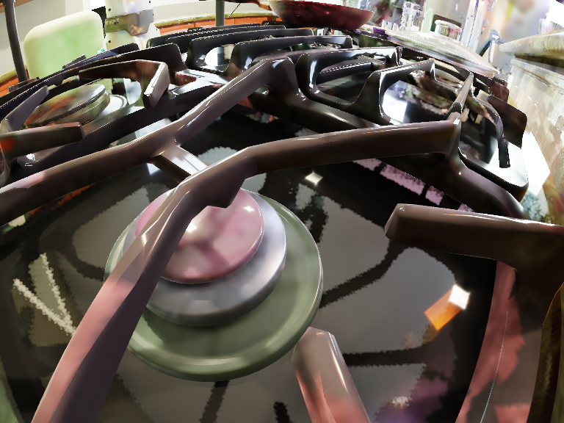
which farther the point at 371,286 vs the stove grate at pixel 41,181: the point at 371,286
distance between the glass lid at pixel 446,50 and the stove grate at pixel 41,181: 388 mm
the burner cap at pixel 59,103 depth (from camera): 162 mm
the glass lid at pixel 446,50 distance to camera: 250 mm
